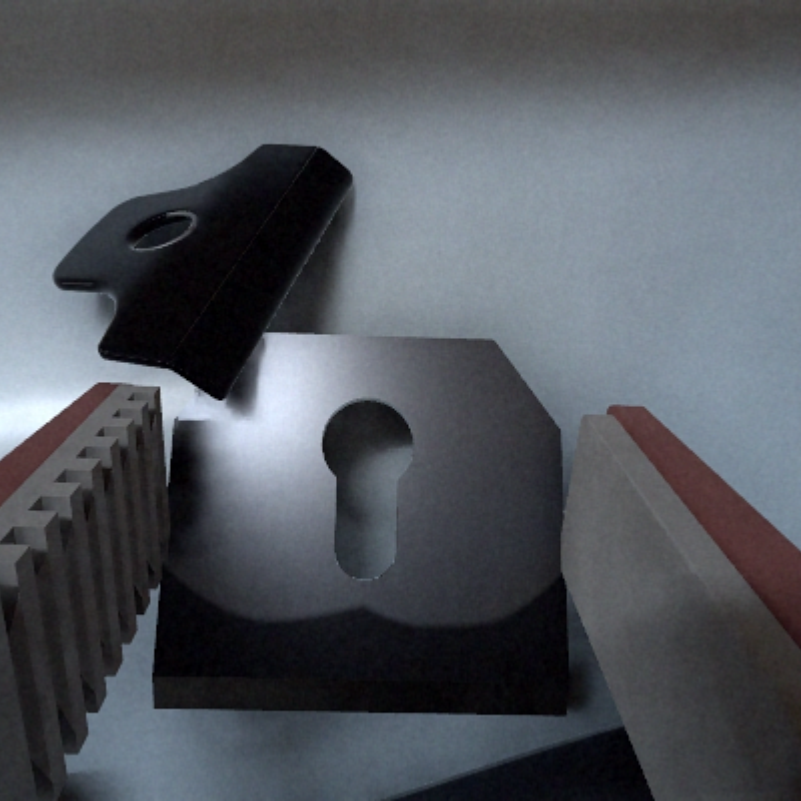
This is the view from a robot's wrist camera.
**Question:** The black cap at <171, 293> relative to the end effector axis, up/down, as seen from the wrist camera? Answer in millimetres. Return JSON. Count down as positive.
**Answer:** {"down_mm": -18}

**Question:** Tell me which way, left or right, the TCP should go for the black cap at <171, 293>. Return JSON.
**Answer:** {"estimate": "left"}

